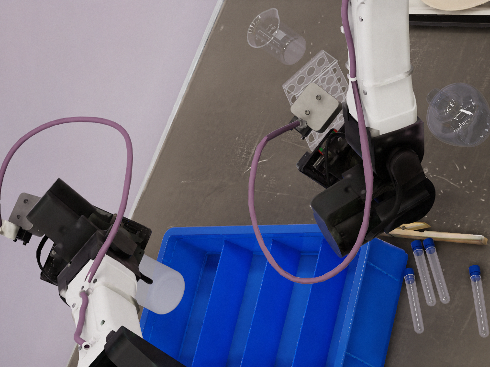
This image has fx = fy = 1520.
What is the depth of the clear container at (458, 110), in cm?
178.1
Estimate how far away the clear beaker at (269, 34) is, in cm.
206.8
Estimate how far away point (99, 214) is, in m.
1.797
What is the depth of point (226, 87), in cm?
216.6
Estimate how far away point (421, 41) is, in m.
1.947
